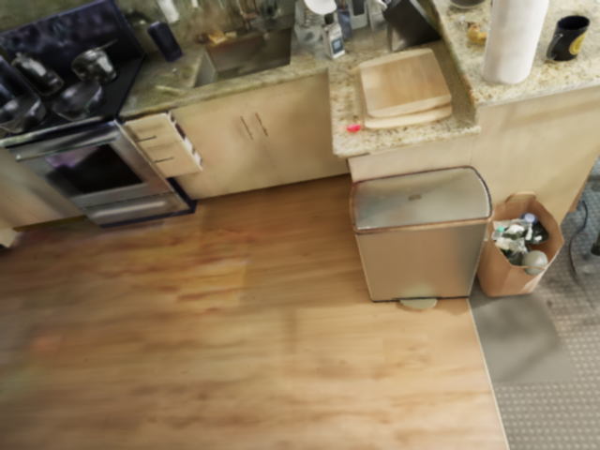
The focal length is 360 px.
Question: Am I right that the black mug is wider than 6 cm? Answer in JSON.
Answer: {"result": true}

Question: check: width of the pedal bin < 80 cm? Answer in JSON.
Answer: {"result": true}

